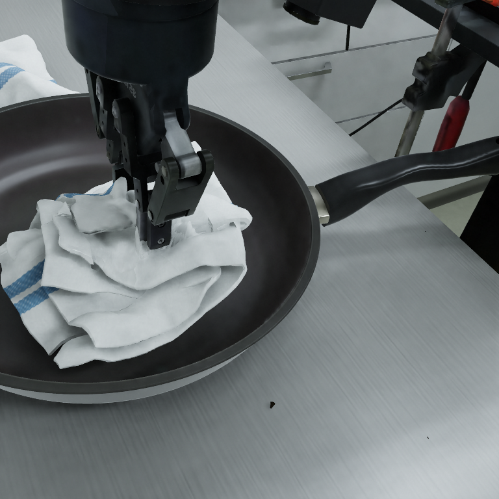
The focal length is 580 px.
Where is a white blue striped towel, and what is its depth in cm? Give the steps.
Pixel: (113, 285)
Opposite edges: (11, 300), (241, 234)
Size in pixels = √((241 − 11)² + (300 − 234)²) = 239 px
True size ≈ 15.3 cm
Depth = focal length × true size / size in pixels = 580 × 15.3 / 239 = 37.1 cm
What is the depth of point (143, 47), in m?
0.26
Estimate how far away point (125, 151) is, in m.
0.32
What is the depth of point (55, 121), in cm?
51.9
